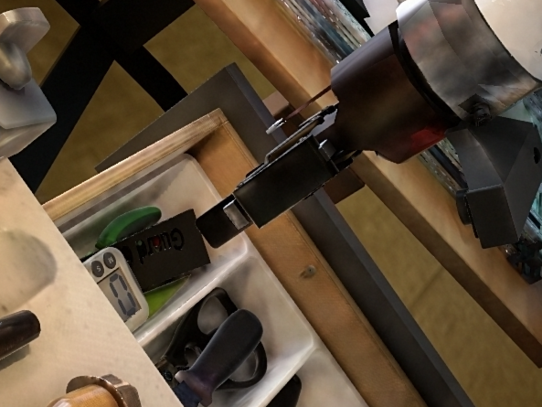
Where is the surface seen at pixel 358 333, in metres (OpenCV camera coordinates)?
(0.071, 0.105, 1.027)

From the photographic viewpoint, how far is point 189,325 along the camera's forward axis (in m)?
0.97

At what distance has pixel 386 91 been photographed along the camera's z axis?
72.3 cm

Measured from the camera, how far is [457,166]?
3.708 feet

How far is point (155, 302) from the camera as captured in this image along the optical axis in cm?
96.2

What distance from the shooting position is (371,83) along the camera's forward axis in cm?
72.7

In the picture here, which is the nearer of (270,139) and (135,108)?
(270,139)

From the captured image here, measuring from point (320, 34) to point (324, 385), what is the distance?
0.969 feet

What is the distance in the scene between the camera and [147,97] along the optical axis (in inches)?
99.94

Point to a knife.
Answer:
(218, 350)

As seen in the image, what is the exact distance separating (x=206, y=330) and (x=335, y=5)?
0.958ft

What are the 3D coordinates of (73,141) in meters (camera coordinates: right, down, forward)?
(-0.353, -0.111, 2.282)

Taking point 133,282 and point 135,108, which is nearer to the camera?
point 133,282

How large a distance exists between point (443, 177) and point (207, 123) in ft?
0.82

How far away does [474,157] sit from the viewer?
0.72m

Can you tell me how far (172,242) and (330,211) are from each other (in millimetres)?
130

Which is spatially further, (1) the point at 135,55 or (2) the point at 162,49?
(2) the point at 162,49

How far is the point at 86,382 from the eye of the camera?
2.002 ft
